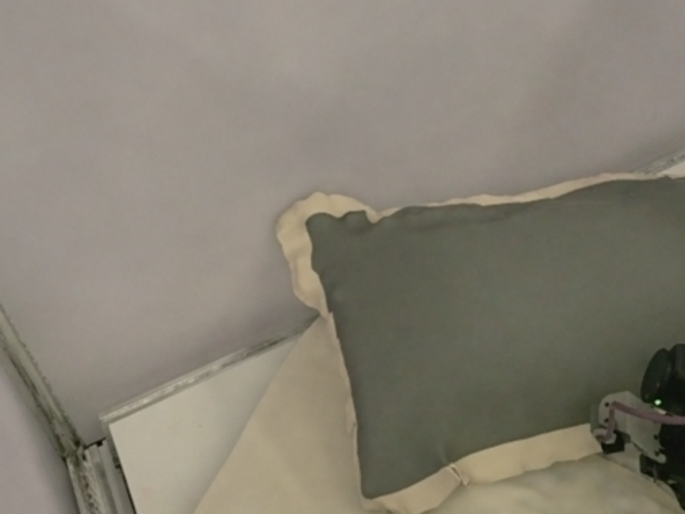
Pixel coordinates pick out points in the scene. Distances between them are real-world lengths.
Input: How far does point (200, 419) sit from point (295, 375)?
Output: Approximately 14.3 centimeters
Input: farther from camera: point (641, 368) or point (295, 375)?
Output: Point (295, 375)
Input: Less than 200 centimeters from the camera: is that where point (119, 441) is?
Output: Yes
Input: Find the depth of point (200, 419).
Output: Approximately 123.2 centimeters
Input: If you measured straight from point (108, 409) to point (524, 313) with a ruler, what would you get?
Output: Approximately 60.1 centimeters
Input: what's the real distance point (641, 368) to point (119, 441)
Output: Approximately 66.6 centimeters
